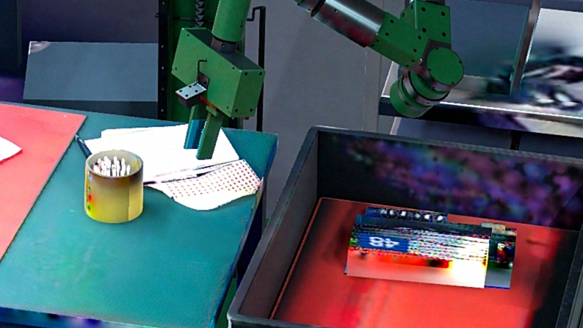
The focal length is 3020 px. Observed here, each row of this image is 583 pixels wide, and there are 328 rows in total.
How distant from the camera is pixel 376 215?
4.485 m

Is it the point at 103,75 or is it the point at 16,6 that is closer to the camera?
the point at 103,75

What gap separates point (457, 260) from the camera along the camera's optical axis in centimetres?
432.9

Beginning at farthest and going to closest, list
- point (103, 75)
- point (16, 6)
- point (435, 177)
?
1. point (16, 6)
2. point (103, 75)
3. point (435, 177)

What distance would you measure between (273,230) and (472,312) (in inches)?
12.07

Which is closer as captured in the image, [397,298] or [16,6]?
[397,298]

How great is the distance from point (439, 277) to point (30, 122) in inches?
27.19

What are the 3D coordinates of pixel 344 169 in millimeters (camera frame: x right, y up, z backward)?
(80, -9, -4554)

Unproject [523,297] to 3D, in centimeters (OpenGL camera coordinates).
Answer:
(33.2, -19.2, -432.9)

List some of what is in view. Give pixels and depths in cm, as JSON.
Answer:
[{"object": "rectangular block", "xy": [432, 260], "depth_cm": 433.3}]

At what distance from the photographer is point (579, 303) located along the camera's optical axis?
430.3 cm

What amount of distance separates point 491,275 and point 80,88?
1137 mm

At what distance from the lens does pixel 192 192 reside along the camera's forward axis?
441.1 cm

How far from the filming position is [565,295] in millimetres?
4148

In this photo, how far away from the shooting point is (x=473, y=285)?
4.345 metres

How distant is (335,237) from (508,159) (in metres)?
0.283

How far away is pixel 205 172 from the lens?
175.61 inches

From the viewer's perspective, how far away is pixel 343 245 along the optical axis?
4440 millimetres
